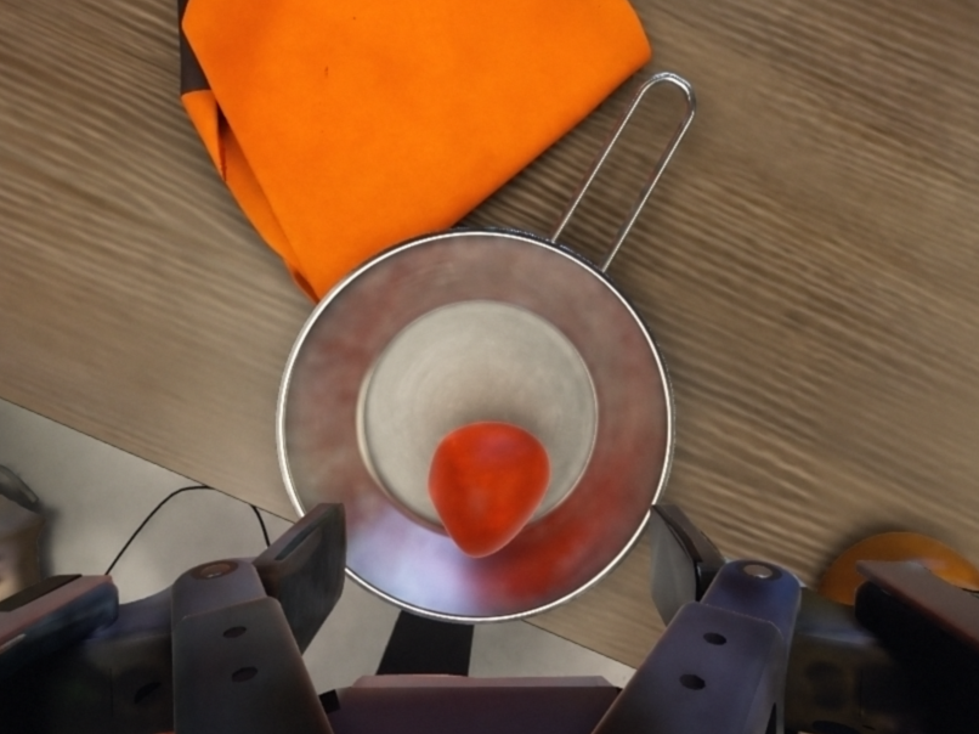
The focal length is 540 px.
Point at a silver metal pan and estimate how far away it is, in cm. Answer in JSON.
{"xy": [394, 351], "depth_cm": 20.8}
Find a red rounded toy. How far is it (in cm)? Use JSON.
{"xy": [465, 487], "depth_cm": 16.9}
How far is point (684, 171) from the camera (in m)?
0.207
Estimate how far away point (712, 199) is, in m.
0.207
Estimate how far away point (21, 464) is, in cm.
89.5
